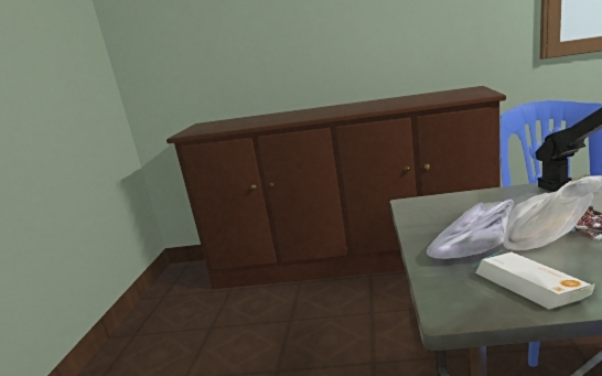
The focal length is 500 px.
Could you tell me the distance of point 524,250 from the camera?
38.42 inches

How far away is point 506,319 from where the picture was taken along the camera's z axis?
75.4cm

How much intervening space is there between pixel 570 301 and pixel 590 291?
3.4 centimetres

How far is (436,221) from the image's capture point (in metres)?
1.219

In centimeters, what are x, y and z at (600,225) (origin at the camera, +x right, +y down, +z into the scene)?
(67.4, 8.2, 101.8)

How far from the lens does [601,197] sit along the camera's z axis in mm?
1179

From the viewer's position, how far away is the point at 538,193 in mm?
1284

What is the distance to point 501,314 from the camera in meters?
0.769

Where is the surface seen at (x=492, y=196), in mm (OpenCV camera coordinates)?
(553, 27, 1320)

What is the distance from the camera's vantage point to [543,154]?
4.172 ft

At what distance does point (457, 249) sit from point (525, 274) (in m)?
0.159

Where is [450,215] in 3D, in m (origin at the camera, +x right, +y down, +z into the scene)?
(0.410, 0.074, 1.238)

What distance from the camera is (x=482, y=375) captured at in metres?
0.818

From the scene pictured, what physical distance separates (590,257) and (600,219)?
0.190 m

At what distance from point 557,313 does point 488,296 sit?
119 millimetres

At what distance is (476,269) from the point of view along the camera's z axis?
934 mm
